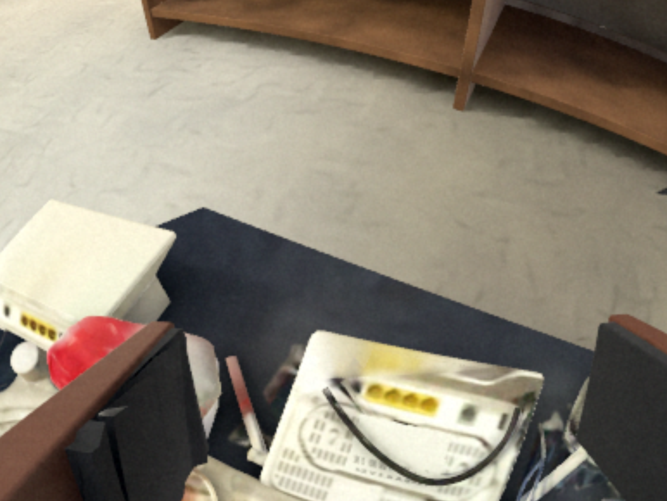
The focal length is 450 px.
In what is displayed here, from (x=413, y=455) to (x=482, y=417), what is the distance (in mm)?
67

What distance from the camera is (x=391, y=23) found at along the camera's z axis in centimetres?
77.5

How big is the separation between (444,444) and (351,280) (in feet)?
0.753

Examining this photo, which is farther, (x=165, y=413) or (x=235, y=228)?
(x=235, y=228)

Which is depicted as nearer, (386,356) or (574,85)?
(386,356)

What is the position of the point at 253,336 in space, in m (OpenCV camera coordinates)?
(-0.087, 0.093, 0.485)

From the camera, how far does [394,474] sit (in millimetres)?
350

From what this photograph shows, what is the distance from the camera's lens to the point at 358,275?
53.3 cm

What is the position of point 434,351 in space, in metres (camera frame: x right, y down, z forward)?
(0.108, 0.109, 0.473)

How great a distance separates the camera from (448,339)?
0.481 m

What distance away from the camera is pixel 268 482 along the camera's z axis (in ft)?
1.177

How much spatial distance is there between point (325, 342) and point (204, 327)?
0.168 meters

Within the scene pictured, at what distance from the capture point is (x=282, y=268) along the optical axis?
539 millimetres

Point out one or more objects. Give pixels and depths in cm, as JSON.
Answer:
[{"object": "white router", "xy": [375, 380], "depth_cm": 37.9}]

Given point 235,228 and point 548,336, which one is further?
point 235,228

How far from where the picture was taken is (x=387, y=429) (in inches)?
14.29

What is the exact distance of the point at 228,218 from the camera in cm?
58.7

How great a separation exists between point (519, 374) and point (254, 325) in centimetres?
28.0
